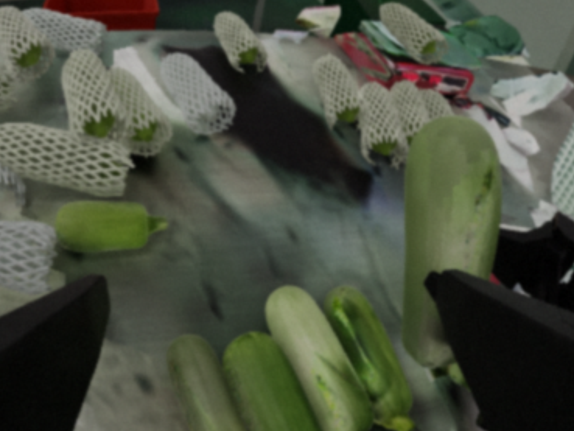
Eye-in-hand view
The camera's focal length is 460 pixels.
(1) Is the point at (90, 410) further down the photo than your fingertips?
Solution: yes
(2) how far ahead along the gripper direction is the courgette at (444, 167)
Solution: approximately 5.3 inches
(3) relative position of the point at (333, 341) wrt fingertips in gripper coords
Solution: right: 3.8 inches, then down: 10.0 inches, then forward: 13.2 inches
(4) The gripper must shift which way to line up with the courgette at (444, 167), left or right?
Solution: right
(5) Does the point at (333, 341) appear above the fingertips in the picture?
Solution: no
